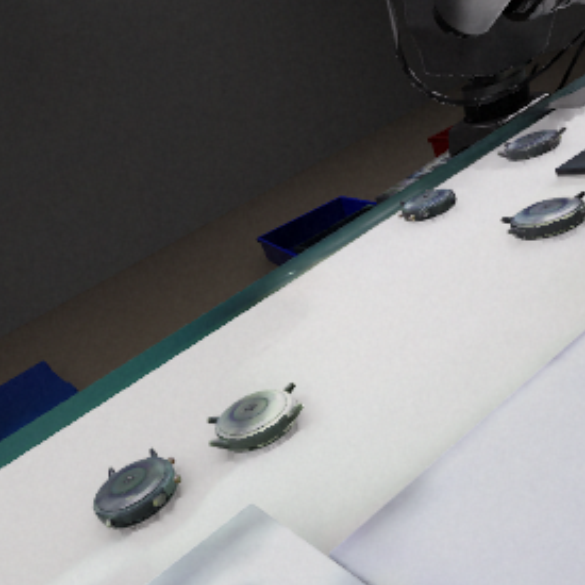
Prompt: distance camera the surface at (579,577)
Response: Estimated at 195 mm.

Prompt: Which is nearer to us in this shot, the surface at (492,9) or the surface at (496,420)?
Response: The surface at (496,420), by the look of it.

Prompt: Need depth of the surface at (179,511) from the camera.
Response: Maybe 320 mm.

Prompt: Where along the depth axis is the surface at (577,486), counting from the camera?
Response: Its depth is about 231 mm.

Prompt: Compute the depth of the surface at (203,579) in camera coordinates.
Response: That's 231 mm.

